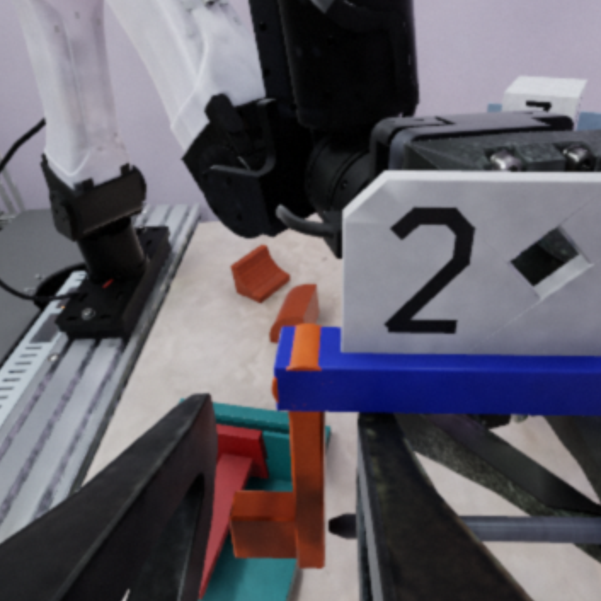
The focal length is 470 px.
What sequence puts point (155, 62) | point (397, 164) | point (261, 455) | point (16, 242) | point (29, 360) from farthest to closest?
1. point (16, 242)
2. point (29, 360)
3. point (261, 455)
4. point (155, 62)
5. point (397, 164)

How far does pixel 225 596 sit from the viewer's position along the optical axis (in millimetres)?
311

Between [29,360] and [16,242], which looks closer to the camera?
[29,360]

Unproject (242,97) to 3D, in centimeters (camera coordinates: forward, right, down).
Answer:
(25.1, -3.1, -11.0)

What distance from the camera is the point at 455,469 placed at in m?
0.139

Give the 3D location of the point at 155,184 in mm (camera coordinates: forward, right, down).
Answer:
(758, -227, -186)

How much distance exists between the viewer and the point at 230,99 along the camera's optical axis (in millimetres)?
247

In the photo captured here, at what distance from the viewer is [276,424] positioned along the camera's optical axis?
0.341m

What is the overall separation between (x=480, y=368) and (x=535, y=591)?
303 millimetres

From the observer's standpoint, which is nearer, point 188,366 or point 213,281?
point 188,366

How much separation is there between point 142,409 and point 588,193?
44.6cm

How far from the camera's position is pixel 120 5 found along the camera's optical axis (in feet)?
0.864

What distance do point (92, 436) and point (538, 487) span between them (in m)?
0.399

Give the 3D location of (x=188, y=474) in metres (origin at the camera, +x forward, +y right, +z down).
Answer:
(0.081, -0.018, 0.028)

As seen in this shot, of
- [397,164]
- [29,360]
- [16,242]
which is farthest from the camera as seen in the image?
[16,242]

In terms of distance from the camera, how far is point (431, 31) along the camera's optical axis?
0.599 m

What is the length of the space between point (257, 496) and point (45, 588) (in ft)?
0.201

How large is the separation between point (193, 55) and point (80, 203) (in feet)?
0.880

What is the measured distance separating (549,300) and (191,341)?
18.69 inches

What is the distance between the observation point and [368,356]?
78 millimetres

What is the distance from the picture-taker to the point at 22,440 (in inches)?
17.17

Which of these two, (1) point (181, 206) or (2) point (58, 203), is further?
(1) point (181, 206)

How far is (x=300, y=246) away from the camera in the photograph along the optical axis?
646mm
